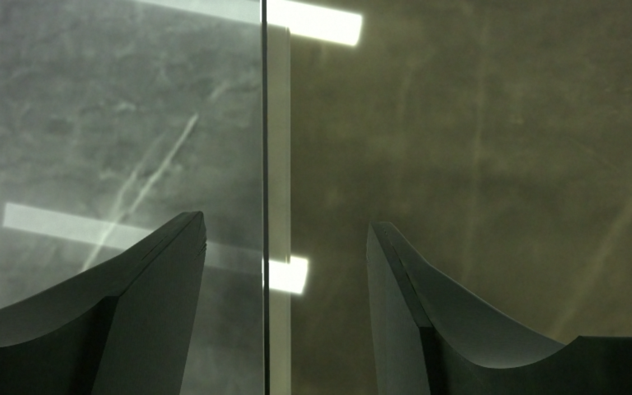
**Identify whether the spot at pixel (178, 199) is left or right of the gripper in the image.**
left

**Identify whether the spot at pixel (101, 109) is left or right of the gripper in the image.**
left

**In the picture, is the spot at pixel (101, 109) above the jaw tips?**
yes

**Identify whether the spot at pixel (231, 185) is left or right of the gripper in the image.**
left

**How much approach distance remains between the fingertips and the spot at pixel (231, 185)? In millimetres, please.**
26mm

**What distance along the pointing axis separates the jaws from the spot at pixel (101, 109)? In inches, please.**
1.7in

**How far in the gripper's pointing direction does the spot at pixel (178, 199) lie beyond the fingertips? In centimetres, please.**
2.3cm

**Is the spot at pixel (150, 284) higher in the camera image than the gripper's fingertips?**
no

